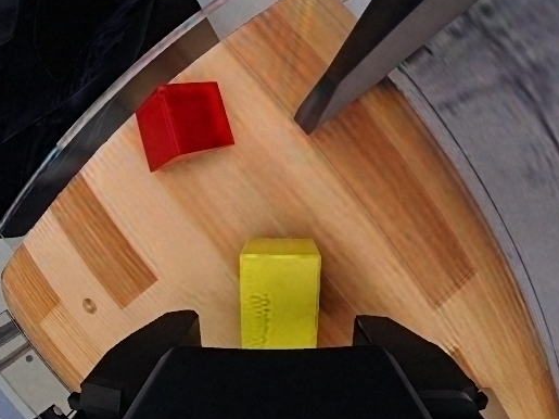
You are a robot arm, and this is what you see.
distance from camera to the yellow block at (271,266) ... 4 inches
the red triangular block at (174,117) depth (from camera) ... 4 inches
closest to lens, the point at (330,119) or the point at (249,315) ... the point at (249,315)
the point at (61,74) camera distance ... 8 inches
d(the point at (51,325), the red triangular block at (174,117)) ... 5 inches
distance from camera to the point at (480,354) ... 6 inches
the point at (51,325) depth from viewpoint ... 5 inches
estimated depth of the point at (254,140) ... 5 inches
